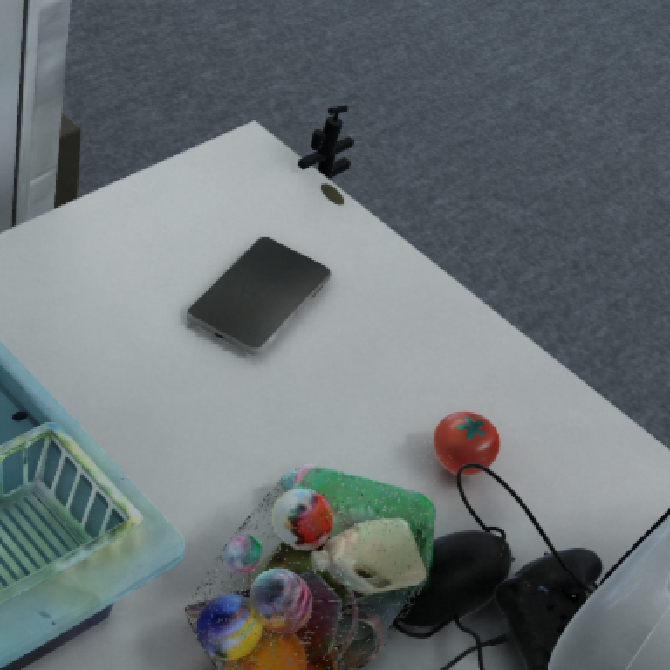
[request] Can you estimate how far the smartphone near (239, 307) is from the toy dish rack near (89, 468), in meters? Answer in JSON.
[reply] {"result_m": 0.35}
[request] Can you estimate how far the red tomato near (452, 438) is from the surface at (466, 409), in meters? Answer in JSON.
[reply] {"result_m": 0.10}
[request] Can you estimate how far the surface at (444, 534) is from the surface at (517, 431), in meters? Answer in JSON.
[reply] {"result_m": 0.16}
[request] Can you estimate how far the surface at (327, 140) is from the surface at (124, 520), in meters? Answer in JSON.
[reply] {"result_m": 0.64}
[request] Can you estimate how far the surface at (46, 339) is from the surface at (276, 655), in meters? Answer in JSON.
[reply] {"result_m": 0.43}
